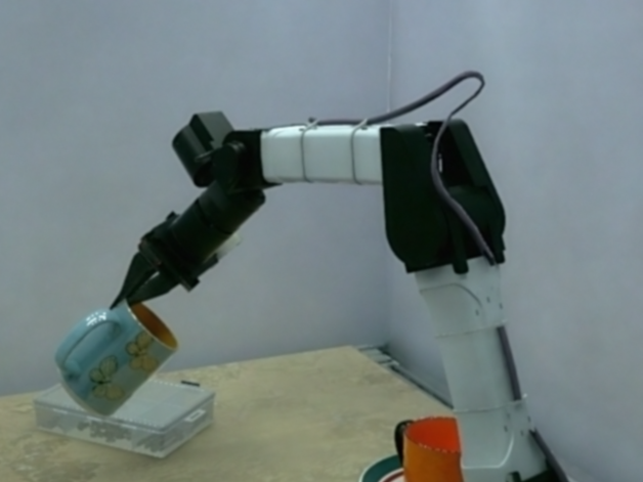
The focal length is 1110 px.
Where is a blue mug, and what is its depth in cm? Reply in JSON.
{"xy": [123, 355], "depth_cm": 120.9}
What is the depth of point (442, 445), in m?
1.221
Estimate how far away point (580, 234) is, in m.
1.336
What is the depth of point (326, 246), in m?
1.739
